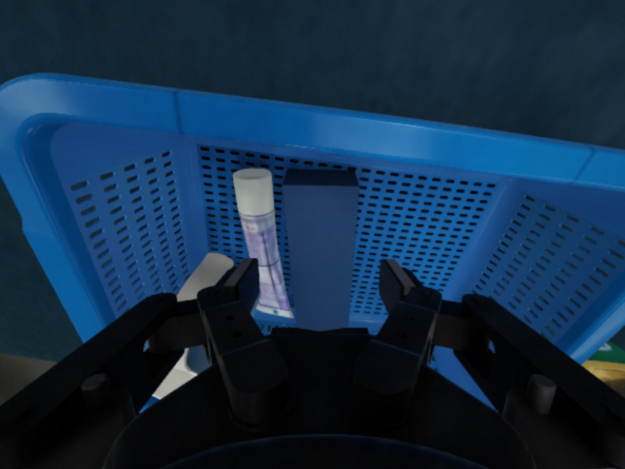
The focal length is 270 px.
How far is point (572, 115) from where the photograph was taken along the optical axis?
20.0 cm

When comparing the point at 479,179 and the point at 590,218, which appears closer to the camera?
the point at 590,218

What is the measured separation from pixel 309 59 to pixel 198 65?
0.078m

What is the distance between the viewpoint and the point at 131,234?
0.621 ft

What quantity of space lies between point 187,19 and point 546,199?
0.281 metres

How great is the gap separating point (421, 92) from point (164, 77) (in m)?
0.184

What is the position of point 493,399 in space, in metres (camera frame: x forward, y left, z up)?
(0.083, -0.057, -0.052)

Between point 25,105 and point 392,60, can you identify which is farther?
point 392,60

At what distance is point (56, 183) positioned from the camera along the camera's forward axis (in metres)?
0.135

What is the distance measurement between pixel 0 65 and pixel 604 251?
16.67 inches

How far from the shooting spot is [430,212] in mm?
240

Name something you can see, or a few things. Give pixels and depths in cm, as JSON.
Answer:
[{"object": "blue basket", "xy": [43, 150], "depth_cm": 12.6}, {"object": "dark blue box", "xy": [319, 240], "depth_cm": 21.6}]

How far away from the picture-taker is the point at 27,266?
0.293m

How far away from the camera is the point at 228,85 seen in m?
0.199

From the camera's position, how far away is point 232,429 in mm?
54

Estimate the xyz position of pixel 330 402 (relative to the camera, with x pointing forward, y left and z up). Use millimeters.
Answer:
(60, -4, -37)

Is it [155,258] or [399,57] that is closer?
[399,57]

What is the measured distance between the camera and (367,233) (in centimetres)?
25.9
